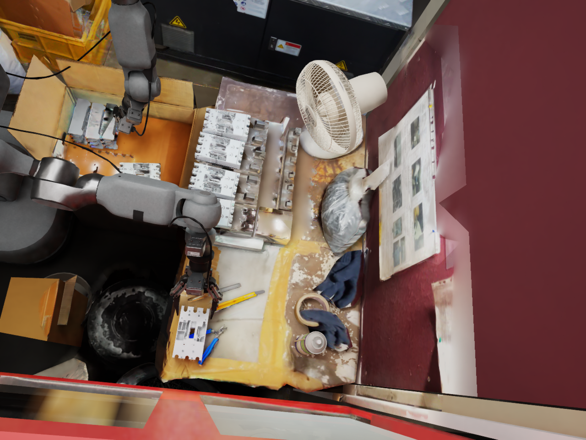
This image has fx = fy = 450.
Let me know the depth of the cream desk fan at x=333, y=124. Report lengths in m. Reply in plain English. By my estimate, the cream desk fan at x=333, y=124 is 1.31 m from the camera.
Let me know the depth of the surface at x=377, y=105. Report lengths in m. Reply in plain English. By my estimate, the surface at x=377, y=105 is 1.29 m from the camera.
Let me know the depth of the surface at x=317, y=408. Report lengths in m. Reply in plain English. By my estimate, the surface at x=317, y=408 is 1.14 m from the camera.
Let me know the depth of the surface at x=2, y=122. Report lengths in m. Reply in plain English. By my estimate, the surface at x=2, y=122 is 1.74 m from the camera.
